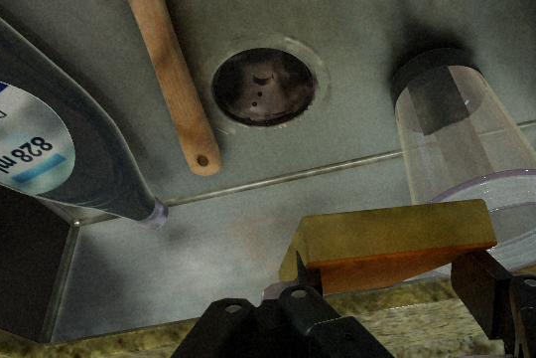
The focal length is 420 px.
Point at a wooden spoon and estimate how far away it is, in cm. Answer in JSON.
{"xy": [170, 59], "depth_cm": 29.2}
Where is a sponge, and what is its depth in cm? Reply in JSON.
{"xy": [411, 247], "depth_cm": 14.2}
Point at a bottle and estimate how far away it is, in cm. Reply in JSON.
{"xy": [38, 149], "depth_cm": 30.8}
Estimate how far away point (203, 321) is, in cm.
10.9
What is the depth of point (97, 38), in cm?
30.5
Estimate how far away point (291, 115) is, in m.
0.396
